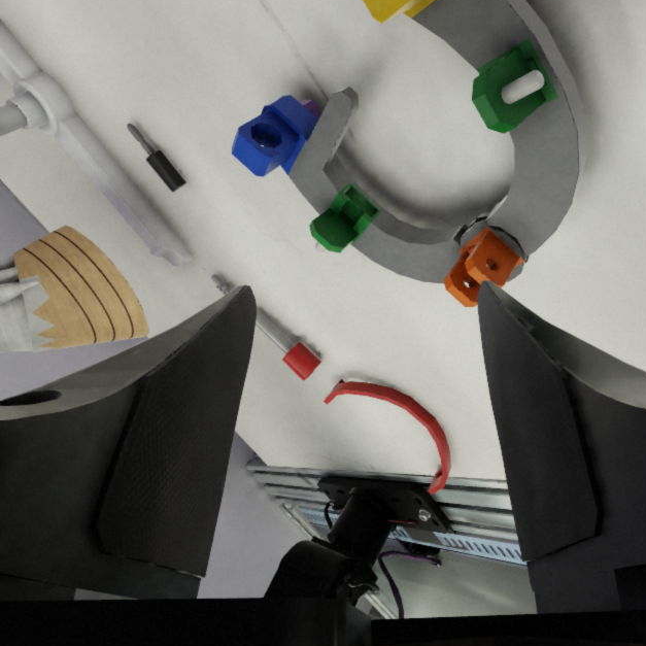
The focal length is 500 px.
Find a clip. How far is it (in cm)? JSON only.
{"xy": [497, 90], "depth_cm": 19.1}
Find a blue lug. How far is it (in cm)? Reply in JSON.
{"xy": [277, 135], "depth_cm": 28.2}
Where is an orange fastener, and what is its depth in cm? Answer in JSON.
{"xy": [495, 250], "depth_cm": 25.0}
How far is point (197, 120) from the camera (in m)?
0.38
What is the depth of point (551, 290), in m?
0.31
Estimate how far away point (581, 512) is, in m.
0.08
